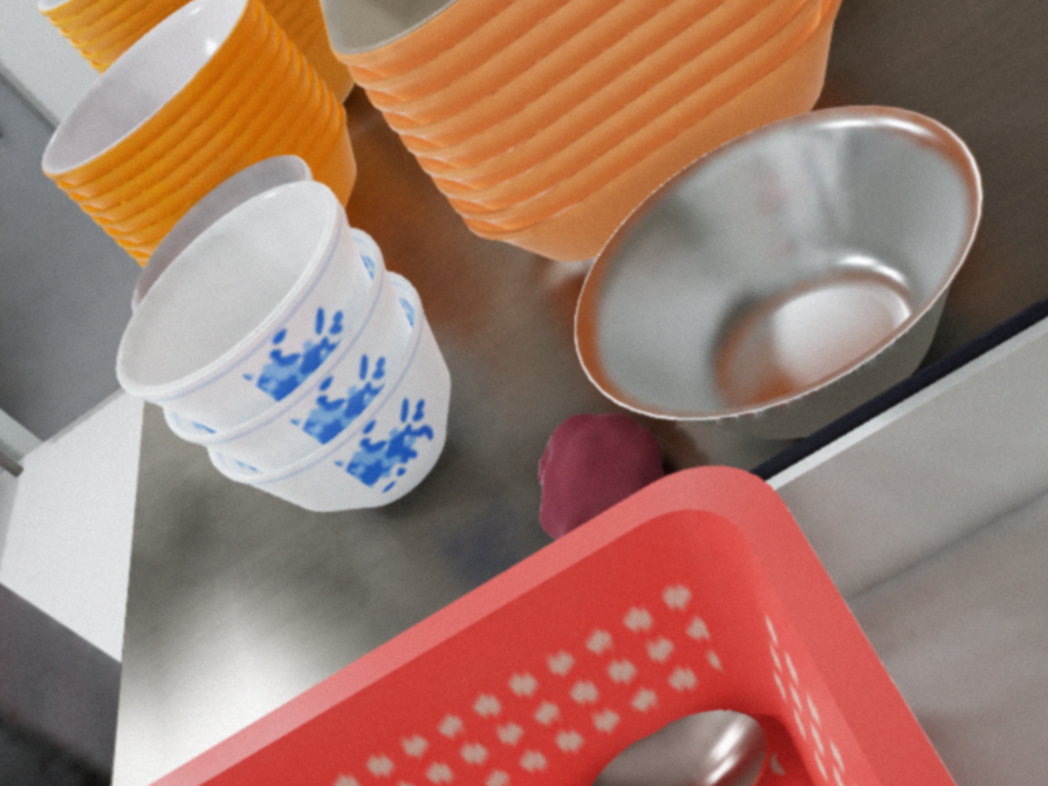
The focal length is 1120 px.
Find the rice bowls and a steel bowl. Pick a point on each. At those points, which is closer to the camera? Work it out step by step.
Rice bowls: pixel (248, 307), depth ≈ 49.5 cm
Steel bowl: pixel (796, 235), depth ≈ 41.9 cm
Comparison: 41.9 < 49.5
Closer: steel bowl
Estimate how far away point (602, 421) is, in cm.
41.4
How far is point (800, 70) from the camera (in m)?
0.425
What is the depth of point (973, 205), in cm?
32.9
